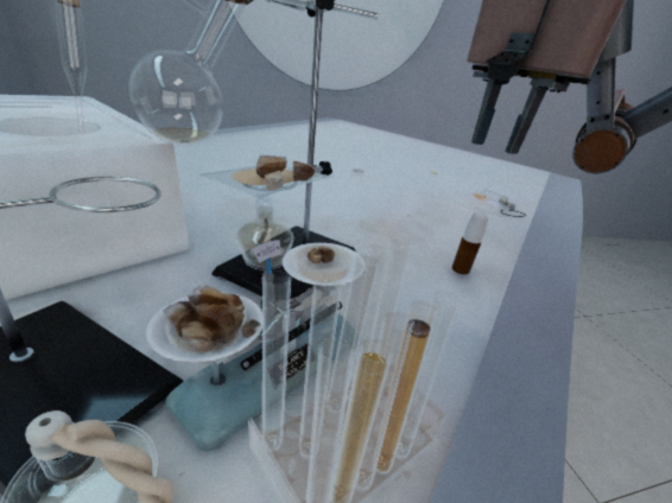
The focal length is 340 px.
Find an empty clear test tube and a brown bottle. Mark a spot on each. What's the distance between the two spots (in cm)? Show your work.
Empty clear test tube: pixel (273, 293), depth ≈ 19.8 cm
Brown bottle: pixel (463, 258), depth ≈ 55.1 cm
Difference in the image plane ≈ 23.0 cm
Depth difference = 55.1 - 19.8 = 35.3 cm
Straight-line distance = √(difference in the image plane² + depth difference²) = √(23.0² + 35.3²) = 42.1 cm
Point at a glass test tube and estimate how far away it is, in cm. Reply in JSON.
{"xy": [367, 363], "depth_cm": 16.2}
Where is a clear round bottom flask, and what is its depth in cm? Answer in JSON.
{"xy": [176, 112], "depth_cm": 36.5}
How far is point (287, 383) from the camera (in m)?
0.325
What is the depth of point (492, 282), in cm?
56.0
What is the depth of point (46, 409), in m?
0.271
